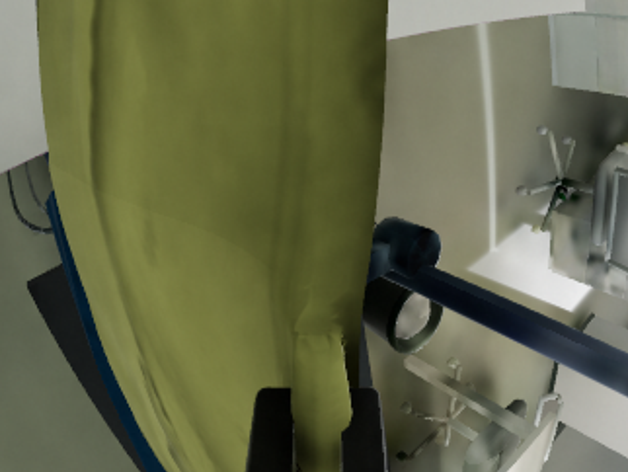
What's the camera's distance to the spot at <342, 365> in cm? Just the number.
7.2
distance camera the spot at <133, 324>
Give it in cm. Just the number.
16.9
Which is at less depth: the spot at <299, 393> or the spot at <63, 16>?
spot at <299, 393>
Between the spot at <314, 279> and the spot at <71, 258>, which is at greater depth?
spot at <71, 258>
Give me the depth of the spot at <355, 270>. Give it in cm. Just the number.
7.1
